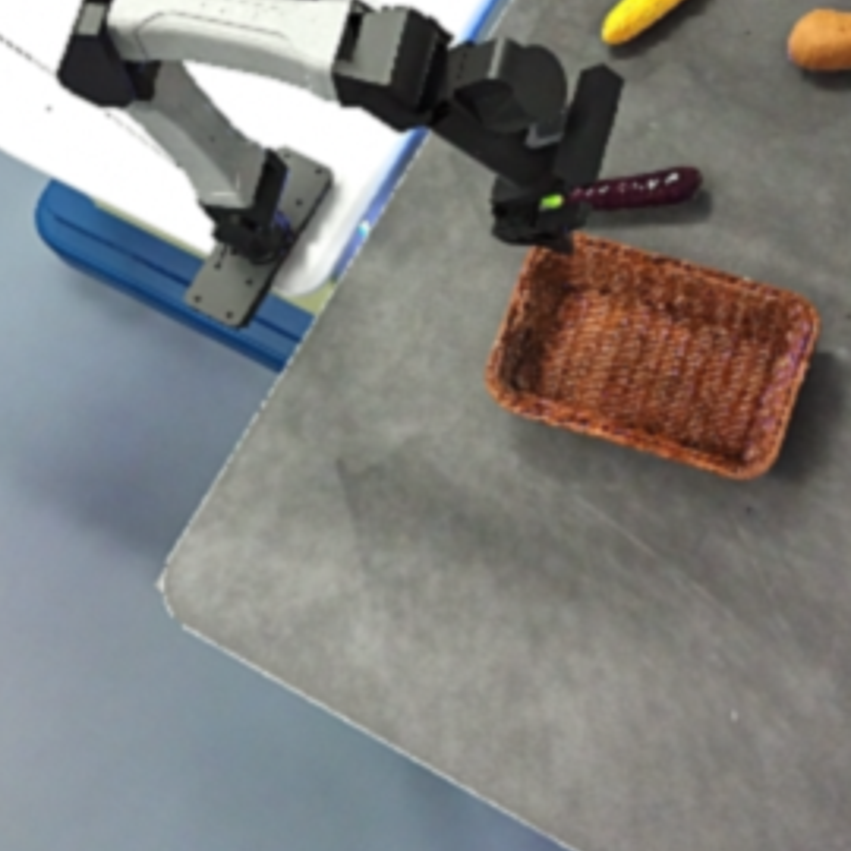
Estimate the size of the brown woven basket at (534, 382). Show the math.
Actual span ≈ 29.0 cm
Edges: (508, 309), (797, 395)
Span in the image = √((797 − 508)² + (395 − 309)²) = 302 px
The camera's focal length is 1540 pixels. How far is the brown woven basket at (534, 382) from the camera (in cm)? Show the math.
Depth = focal length × actual span ÷ span in the image = 1540 × 29.0 ÷ 302 = 147.9 cm
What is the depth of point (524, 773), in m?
1.437
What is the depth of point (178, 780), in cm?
223.9
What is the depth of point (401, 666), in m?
1.481
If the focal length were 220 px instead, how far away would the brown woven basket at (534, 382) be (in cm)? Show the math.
Depth = focal length × actual span ÷ span in the image = 220 × 29.0 ÷ 302 = 21.1 cm
